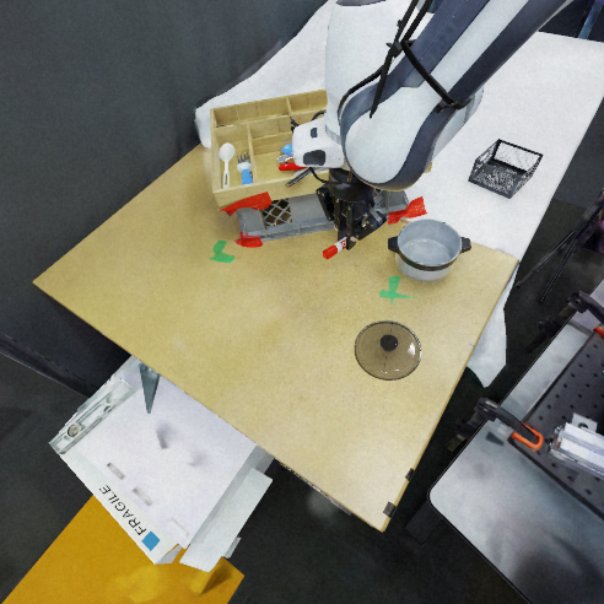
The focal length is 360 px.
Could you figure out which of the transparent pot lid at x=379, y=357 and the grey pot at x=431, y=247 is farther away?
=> the grey pot
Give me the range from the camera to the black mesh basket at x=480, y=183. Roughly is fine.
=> 87 cm
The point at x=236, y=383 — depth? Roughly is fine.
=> 66 cm
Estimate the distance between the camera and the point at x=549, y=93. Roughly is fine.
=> 105 cm
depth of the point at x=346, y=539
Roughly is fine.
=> 110 cm
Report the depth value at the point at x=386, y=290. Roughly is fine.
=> 74 cm
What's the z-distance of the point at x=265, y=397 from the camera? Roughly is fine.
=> 64 cm
